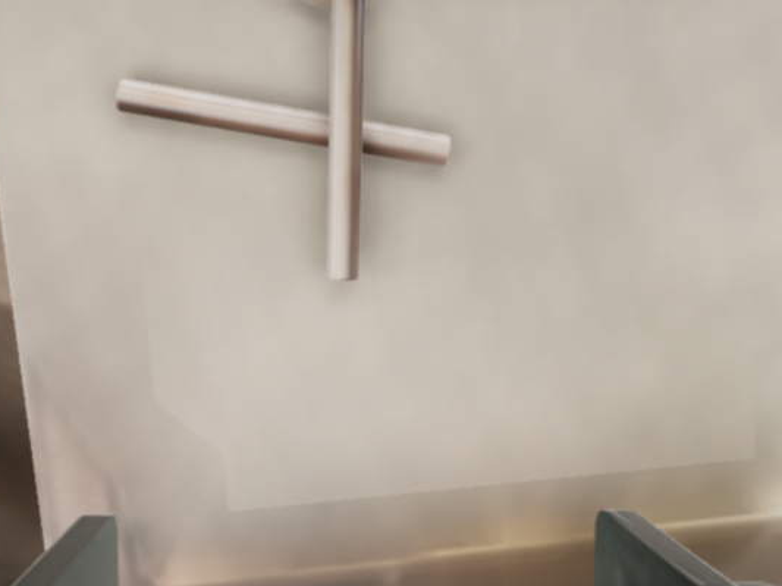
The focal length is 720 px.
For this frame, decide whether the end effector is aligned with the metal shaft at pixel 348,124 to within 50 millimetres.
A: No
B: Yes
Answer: A
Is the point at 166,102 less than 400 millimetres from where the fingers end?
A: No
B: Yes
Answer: B
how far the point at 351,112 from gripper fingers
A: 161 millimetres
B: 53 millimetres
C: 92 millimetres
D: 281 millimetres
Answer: A
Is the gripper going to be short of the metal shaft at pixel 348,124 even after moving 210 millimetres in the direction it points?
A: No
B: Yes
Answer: A
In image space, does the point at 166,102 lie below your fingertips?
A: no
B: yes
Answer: A
